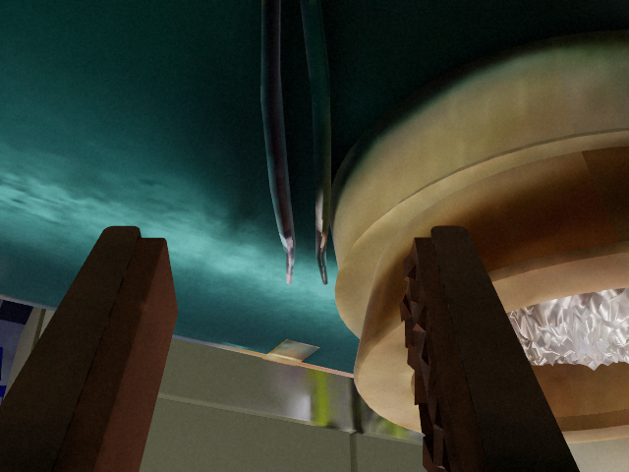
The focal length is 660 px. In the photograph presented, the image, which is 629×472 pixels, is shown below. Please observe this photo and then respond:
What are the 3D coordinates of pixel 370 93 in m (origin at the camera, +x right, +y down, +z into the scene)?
(0.011, -0.028, 0.131)

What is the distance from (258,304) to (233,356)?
94.0cm

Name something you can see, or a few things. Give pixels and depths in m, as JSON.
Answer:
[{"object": "black tweezers", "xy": [278, 183], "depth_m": 0.138}]

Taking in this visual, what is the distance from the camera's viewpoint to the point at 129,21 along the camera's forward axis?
4.58 inches

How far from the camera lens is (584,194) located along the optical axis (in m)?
0.10

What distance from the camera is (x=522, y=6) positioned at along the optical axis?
0.11 m

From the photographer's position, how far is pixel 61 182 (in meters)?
0.15

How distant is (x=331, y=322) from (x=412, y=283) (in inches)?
5.67

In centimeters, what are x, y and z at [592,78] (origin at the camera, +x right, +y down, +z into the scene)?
(4.8, -2.7, 11.4)

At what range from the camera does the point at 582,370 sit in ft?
0.56

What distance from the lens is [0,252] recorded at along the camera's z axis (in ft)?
0.59

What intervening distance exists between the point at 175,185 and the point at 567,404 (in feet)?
0.37

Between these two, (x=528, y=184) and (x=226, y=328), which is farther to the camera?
(x=226, y=328)

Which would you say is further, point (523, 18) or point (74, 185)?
point (74, 185)

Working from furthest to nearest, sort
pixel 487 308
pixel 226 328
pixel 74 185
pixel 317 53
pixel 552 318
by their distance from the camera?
pixel 226 328, pixel 74 185, pixel 552 318, pixel 317 53, pixel 487 308

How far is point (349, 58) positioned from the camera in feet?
0.41

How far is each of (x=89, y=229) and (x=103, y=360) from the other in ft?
0.38

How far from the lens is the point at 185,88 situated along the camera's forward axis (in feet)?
0.42
